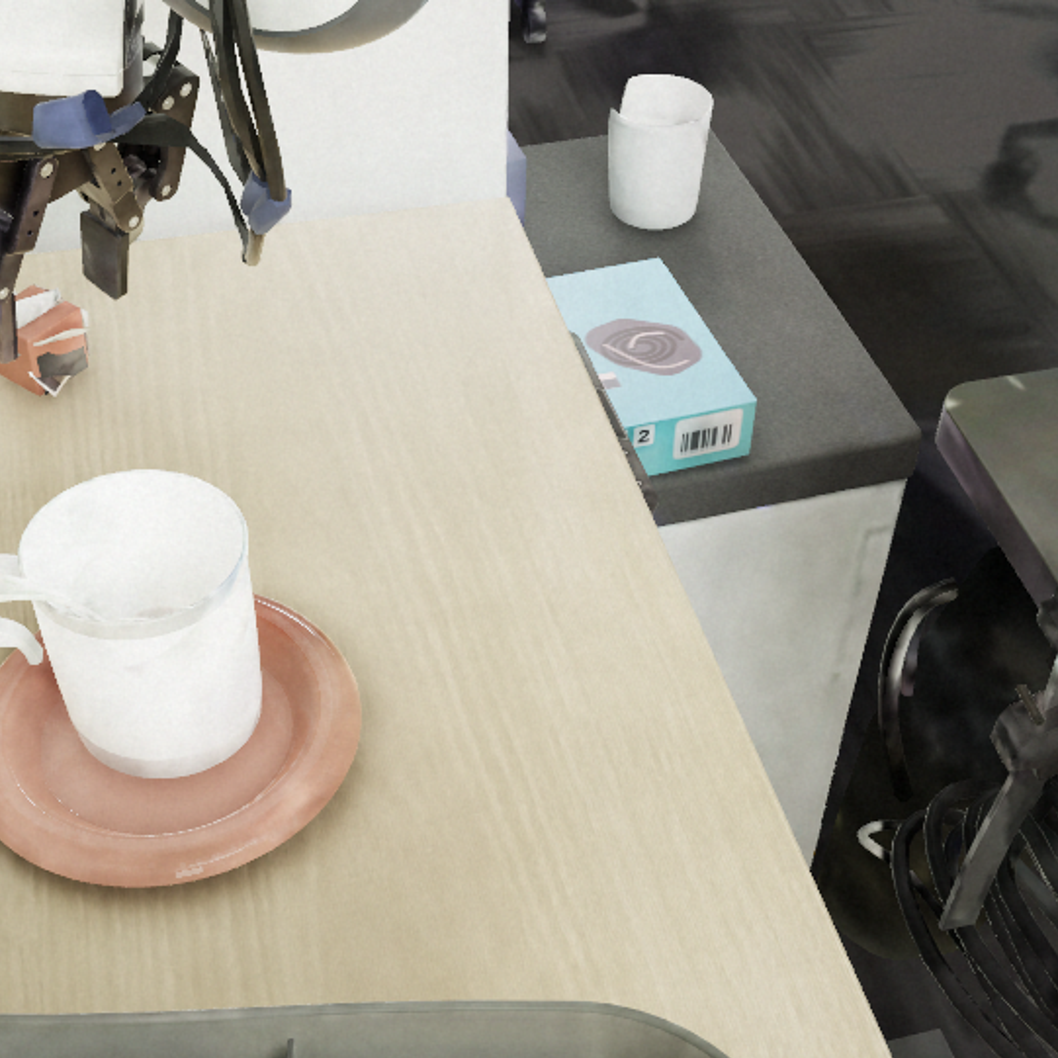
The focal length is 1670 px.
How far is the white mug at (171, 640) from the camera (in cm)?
56.6
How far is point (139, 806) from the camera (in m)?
0.572
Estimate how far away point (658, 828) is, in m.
0.575
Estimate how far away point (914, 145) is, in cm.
235.7
